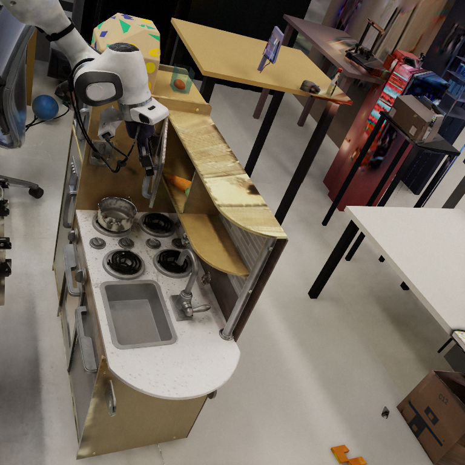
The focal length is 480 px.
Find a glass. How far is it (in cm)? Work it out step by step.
Position in the image: (182, 79)
Opposite edges: (179, 93), (185, 65)
Apparent size = sqrt((185 - 179)^2 + (93 - 65)^2) = 29 px
Actual size: about 9.9 cm
Distance = focal length * actual size / apparent size = 480 * 9.9 / 29 = 163.9 cm
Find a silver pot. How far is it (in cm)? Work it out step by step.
Position in the image: (117, 213)
Opposite edges: (98, 213), (136, 213)
Apparent size = 136 - 98 = 38 px
Actual size: about 12.9 cm
Distance = focal length * actual size / apparent size = 480 * 12.9 / 38 = 162.9 cm
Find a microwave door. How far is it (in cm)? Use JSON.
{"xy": [156, 177], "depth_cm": 136.8}
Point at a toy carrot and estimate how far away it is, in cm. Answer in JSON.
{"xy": [184, 188], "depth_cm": 150.3}
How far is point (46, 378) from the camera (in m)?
1.777
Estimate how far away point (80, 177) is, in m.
1.605
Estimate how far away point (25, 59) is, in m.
1.955
